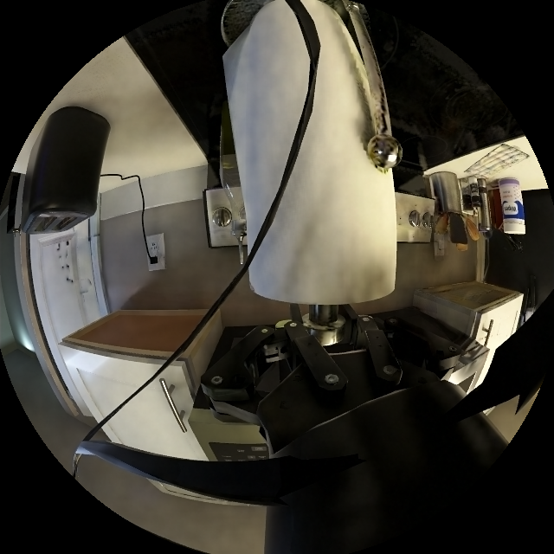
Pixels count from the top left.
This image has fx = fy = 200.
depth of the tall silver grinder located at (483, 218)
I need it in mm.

436 mm.

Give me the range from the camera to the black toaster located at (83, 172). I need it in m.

0.174 m.

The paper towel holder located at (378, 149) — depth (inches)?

2.8 in.

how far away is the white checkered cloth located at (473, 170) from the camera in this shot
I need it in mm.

374 mm.

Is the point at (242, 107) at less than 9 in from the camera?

Yes.

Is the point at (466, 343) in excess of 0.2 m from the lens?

Yes.

